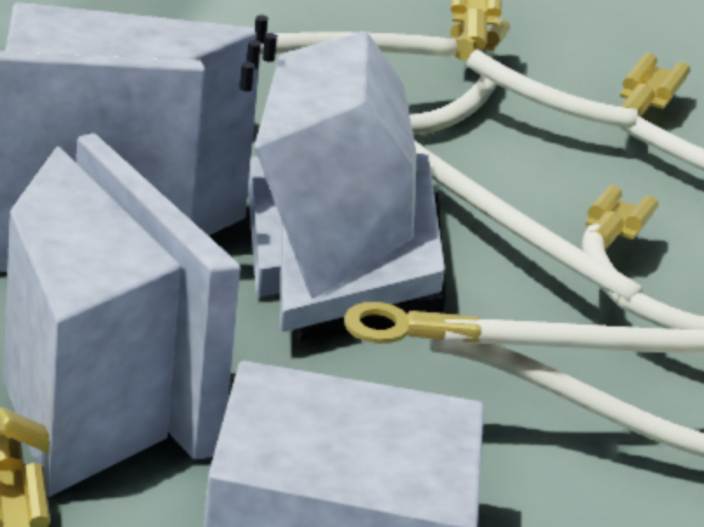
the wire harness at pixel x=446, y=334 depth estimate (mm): 292
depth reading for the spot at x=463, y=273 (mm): 330
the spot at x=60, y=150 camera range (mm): 301
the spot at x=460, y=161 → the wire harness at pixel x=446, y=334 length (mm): 64
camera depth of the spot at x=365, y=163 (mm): 312
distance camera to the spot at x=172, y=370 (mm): 291
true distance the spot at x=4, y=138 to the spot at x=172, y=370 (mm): 37
